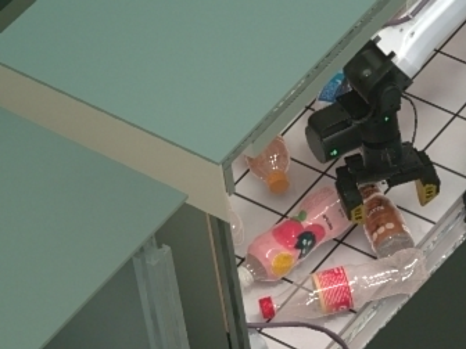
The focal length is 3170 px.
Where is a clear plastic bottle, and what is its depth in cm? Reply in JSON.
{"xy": [318, 292], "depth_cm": 442.7}
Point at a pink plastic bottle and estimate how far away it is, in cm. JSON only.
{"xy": [264, 258], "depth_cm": 447.4}
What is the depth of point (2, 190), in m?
3.25
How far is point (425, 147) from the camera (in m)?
4.68
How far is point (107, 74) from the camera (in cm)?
335.5
